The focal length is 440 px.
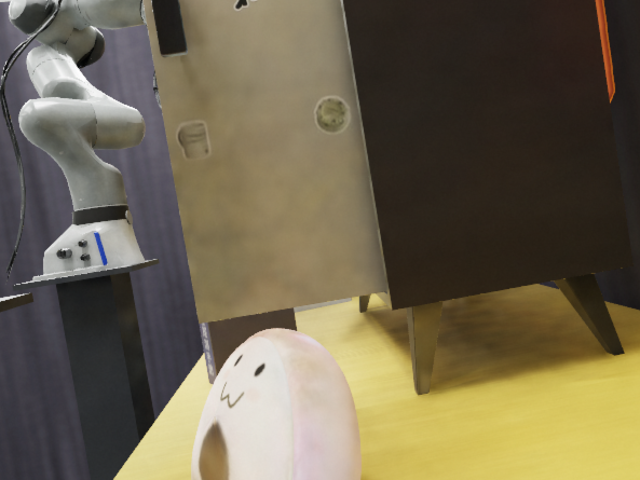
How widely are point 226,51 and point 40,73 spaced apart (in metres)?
0.759

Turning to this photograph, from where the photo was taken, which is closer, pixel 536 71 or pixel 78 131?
pixel 536 71

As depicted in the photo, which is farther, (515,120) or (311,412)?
(515,120)

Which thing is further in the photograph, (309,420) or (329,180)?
(329,180)

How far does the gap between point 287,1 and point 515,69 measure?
0.960 ft

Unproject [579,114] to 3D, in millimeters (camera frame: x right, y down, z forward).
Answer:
(324, -156, 528)

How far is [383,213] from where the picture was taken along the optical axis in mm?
522

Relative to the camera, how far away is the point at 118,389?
99.6 centimetres

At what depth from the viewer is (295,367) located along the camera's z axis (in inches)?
12.89

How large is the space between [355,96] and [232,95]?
0.498ft

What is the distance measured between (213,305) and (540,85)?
0.488m

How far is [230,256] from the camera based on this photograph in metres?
0.549

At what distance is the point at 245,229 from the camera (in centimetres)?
54.8

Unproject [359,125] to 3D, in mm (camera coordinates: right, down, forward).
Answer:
(50, -143, 542)

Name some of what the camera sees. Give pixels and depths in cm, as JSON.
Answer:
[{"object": "plush toy", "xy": [272, 425], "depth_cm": 30.1}]

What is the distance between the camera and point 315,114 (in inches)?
21.30

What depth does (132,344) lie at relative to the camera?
1.047 metres

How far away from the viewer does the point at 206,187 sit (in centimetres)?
54.5
